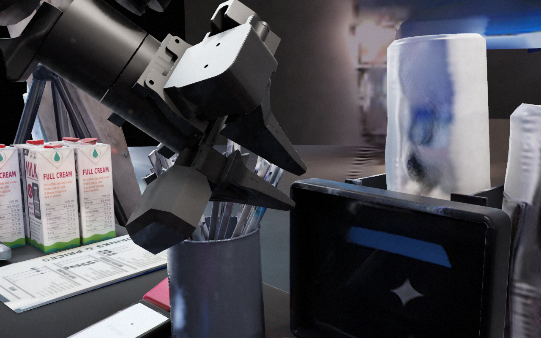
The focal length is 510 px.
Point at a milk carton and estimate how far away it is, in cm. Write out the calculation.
Position in the image: (49, 184)
Endpoints: (48, 148), (56, 251)
Size in pixels = sqrt((56 - 48)^2 + (251 - 148)^2) = 103 px
True size: about 19.4 cm
Depth = focal length * true size / size in pixels = 510 * 19.4 / 103 = 96.1 cm
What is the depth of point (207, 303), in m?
0.494
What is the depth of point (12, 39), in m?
0.307
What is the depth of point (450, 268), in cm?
38.1
